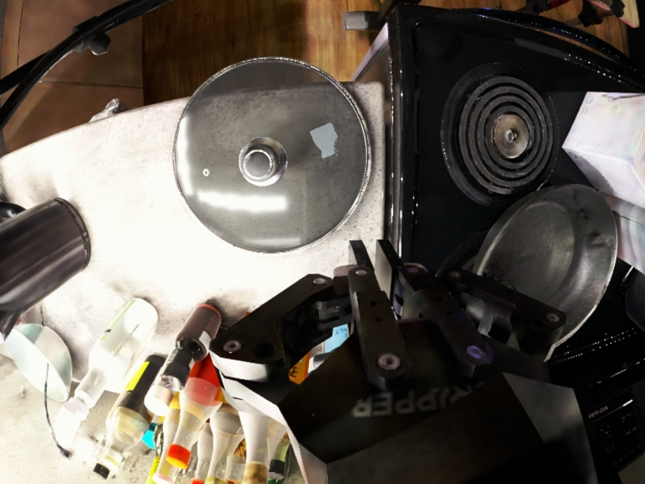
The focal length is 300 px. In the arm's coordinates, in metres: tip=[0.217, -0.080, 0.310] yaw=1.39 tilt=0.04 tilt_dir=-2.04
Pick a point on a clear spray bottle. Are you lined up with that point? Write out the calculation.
Clear spray bottle: at (124, 335)
Spot straight below the gripper: (343, 183)
Gap right in the image ≈ -0.331 m
Gap up in the image ≈ -0.196 m
Image right, in the arm's axes = (cos(yaw), sin(yaw)) = (cos(1.39), sin(1.39)) = (0.180, 0.984)
Image up, in the arm's axes = (-sin(yaw), cos(yaw)) = (-0.984, 0.180)
Move = gap right × image right + gap up × image up = -0.331 × (0.180, 0.984) + (-0.196) × (-0.984, 0.180) = (0.133, -0.361) m
Target = tip + move = (0.217, -0.080) + (0.133, -0.361) = (0.350, -0.441) m
Distance to move = √(0.133² + (-0.361)²) = 0.385 m
Lined up (within 0.02 m)? 0.385 ≥ 0.02, so no
